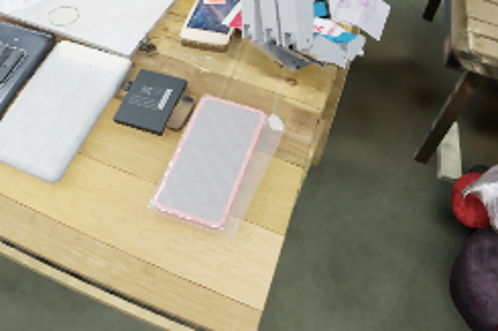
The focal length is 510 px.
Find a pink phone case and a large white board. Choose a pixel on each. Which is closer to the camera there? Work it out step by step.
Pink phone case: pixel (232, 151), depth: about 57.2 cm
Large white board: pixel (108, 19), depth: about 64.8 cm
Depths: 57.2 < 64.8
Answer: pink phone case
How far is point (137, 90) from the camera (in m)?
0.60
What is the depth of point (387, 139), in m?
1.49
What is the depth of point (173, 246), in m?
0.54
